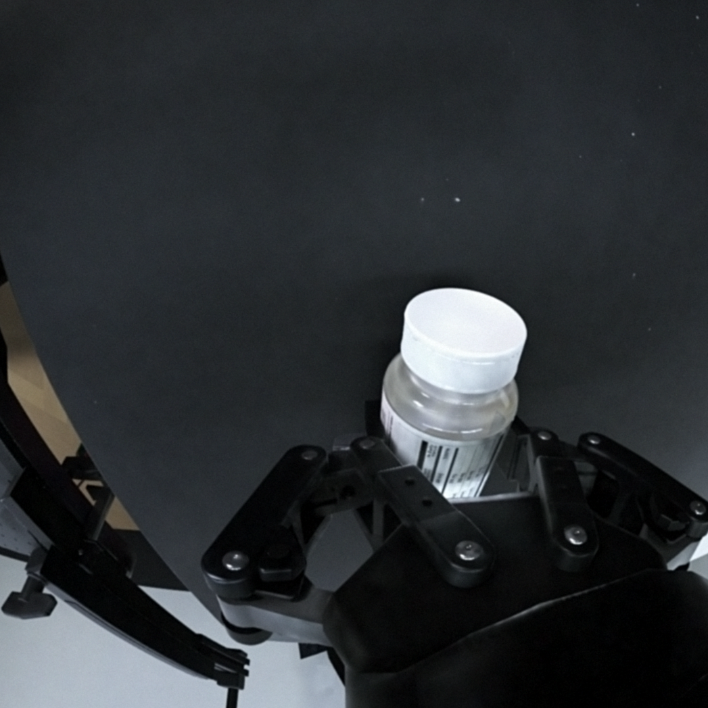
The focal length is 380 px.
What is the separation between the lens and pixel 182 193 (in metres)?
0.124

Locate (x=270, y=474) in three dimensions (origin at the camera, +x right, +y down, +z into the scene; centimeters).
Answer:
(-2.4, 3.4, 10.3)

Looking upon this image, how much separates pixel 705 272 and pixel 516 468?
154mm

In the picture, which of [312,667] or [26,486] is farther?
[312,667]

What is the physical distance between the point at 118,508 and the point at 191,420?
1839 mm

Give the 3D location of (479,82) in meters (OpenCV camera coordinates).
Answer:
(0.043, -0.095, 0.104)

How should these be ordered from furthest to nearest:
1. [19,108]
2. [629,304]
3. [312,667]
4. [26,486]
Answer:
1. [312,667]
2. [26,486]
3. [629,304]
4. [19,108]

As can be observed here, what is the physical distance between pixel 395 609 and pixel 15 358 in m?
1.577

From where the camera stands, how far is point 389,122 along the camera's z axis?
0.113m

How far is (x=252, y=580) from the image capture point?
0.067 metres

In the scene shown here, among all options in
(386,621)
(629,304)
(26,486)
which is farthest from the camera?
(26,486)

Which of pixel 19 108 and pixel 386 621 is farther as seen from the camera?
pixel 19 108

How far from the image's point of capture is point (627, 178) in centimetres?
11.8

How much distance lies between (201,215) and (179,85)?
0.051 m

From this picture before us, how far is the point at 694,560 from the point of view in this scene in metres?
0.988

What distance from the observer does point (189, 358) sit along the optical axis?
165 millimetres

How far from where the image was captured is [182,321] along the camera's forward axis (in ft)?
0.505

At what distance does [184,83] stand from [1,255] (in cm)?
12.6

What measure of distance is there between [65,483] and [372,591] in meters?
0.322

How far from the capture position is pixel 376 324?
0.517 ft

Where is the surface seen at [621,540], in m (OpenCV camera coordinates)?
(0.065, 0.044, 0.069)

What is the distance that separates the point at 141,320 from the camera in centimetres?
15.3

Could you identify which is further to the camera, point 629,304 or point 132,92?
point 629,304
